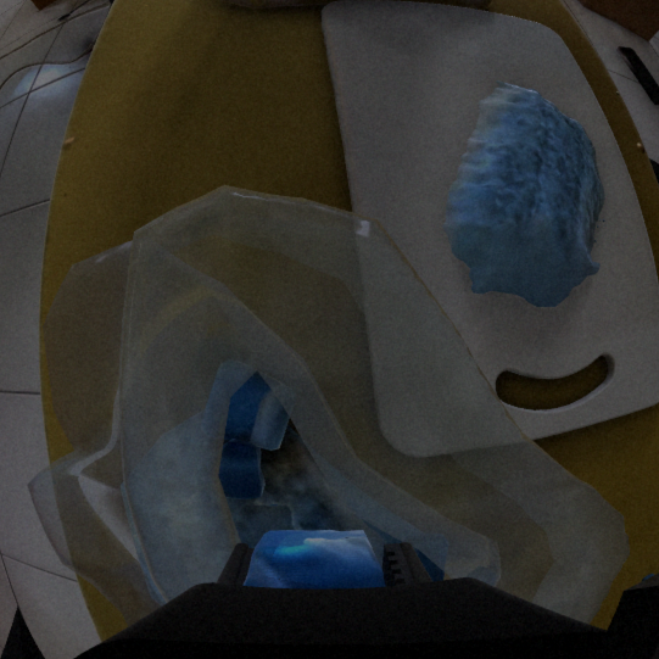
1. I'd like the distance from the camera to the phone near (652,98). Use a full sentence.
From where the picture was taken, the phone near (652,98) is about 0.467 meters away.
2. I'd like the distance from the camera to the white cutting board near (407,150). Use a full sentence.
From where the picture was taken, the white cutting board near (407,150) is about 0.176 meters away.
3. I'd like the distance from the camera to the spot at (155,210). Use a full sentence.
From where the picture was taken, the spot at (155,210) is about 0.180 meters away.
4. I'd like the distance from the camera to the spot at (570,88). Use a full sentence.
From where the picture was taken, the spot at (570,88) is about 0.184 meters away.
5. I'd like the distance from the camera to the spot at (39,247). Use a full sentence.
From where the picture was taken, the spot at (39,247) is about 0.430 meters away.
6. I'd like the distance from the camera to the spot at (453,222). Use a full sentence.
From where the picture was taken, the spot at (453,222) is about 0.169 meters away.
